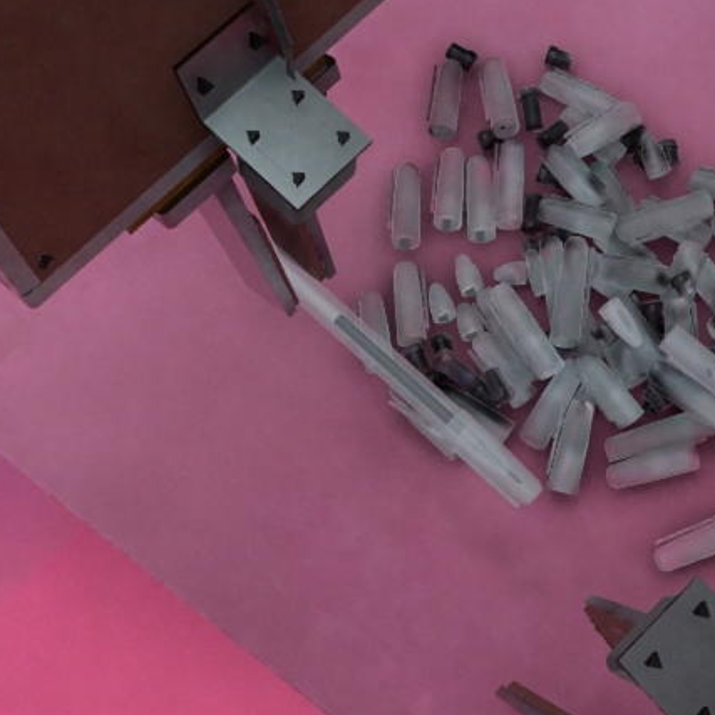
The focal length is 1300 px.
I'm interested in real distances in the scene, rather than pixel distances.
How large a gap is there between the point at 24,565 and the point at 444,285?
0.184m

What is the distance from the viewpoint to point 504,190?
0.497 metres

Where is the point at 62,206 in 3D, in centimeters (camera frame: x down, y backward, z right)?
(-3.6, -31.5, -7.1)

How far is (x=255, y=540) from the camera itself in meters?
0.458

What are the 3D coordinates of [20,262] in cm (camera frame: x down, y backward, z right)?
(-2.3, -31.5, -8.1)

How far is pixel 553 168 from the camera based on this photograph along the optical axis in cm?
49.6

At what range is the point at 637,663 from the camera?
0.917 feet

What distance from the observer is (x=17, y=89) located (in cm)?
28.9

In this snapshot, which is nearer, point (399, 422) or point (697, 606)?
point (697, 606)

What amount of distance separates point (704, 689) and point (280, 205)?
0.520 ft

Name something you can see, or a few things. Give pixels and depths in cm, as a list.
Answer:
- loose pen cap (573, 273): 46.6 cm
- clear pen (360, 334): 41.3 cm
- loose pen plug (499, 392): 46.3 cm

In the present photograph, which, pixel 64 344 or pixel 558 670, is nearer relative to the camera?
pixel 558 670

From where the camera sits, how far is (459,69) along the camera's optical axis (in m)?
0.518

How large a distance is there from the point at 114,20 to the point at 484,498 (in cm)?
23.3

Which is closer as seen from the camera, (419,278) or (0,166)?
(0,166)

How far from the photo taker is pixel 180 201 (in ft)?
1.135

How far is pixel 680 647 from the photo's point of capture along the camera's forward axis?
0.282 meters

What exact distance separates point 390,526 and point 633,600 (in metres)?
0.089
